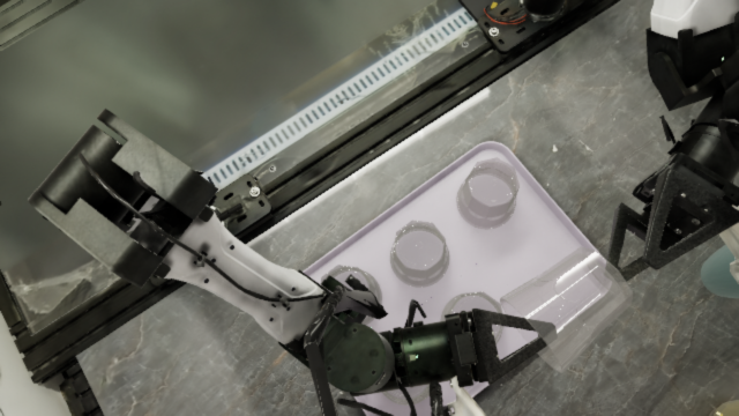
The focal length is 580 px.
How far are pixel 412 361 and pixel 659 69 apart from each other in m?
0.38

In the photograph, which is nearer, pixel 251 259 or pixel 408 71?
pixel 251 259

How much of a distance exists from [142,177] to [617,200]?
64.7cm

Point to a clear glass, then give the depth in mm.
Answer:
(574, 287), 501 mm

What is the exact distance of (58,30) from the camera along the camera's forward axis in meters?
0.97

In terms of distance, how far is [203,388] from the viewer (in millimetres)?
796

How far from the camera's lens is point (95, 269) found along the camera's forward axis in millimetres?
850

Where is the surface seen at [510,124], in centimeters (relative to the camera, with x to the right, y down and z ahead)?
(21.0, -12.4, 85.8)

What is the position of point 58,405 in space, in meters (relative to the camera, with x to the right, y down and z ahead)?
(-0.452, 0.286, 0.839)

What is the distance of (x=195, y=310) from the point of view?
826 millimetres

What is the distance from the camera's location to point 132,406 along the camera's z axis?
0.80 metres

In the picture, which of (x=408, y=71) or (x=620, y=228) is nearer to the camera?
(x=620, y=228)

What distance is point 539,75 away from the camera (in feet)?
2.87

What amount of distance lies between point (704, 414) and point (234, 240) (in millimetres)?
641

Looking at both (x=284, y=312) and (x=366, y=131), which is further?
(x=366, y=131)

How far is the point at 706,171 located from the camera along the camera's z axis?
1.628ft

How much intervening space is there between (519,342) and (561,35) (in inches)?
18.40

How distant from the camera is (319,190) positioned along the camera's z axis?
85.3 cm
